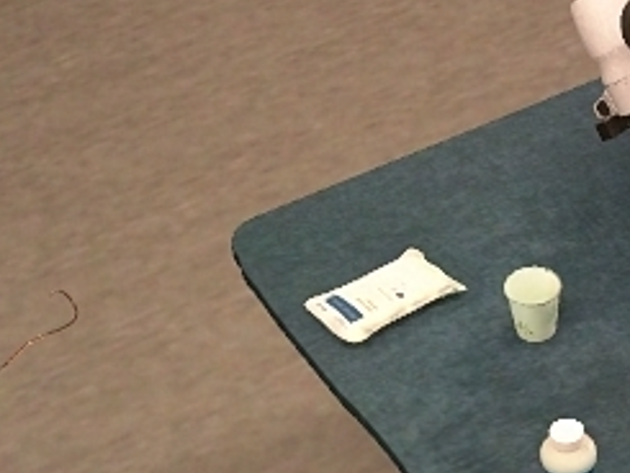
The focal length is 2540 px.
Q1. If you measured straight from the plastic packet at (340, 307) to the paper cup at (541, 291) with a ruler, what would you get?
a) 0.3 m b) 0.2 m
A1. a) 0.3 m

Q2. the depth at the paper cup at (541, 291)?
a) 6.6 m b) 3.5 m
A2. b) 3.5 m

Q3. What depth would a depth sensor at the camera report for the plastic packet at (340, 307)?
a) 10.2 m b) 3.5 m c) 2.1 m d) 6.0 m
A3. b) 3.5 m

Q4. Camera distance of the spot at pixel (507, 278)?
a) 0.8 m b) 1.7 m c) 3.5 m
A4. c) 3.5 m

